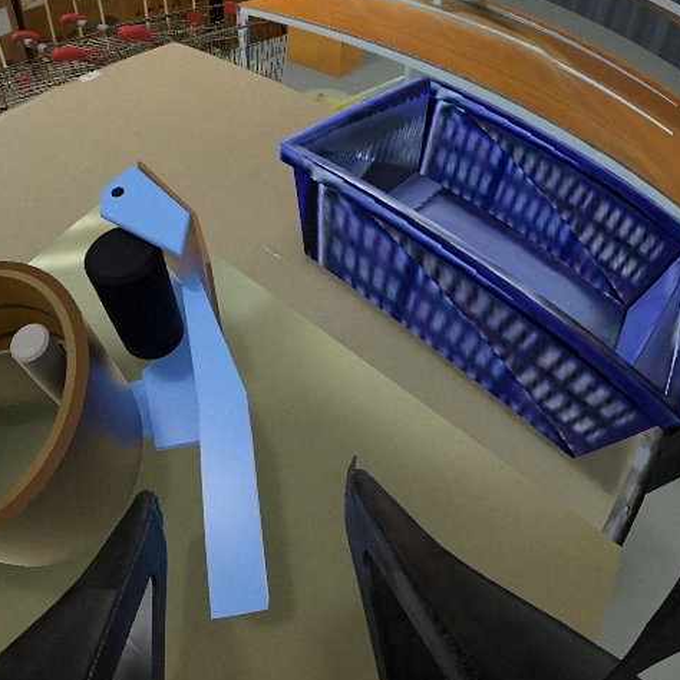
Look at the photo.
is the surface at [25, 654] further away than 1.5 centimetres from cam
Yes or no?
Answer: Yes.
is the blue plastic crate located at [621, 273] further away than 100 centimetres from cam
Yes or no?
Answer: No.
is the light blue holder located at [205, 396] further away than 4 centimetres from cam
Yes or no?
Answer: Yes.
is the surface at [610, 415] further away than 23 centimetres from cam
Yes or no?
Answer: Yes.
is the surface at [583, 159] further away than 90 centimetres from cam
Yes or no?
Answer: No.
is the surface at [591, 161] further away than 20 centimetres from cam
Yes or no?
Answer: Yes.
